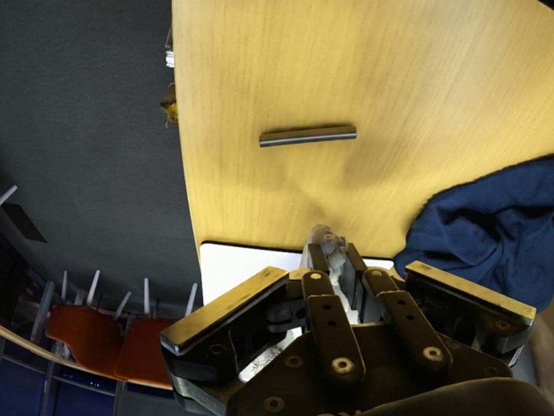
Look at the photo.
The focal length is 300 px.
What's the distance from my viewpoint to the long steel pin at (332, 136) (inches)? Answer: 7 in
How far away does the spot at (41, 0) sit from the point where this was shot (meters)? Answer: 0.61 m
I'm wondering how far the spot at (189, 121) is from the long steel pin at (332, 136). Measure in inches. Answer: 3 in
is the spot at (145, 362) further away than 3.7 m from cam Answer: no
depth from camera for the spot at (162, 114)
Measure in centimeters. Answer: 101 cm
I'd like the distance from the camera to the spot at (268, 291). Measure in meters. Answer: 0.11 m
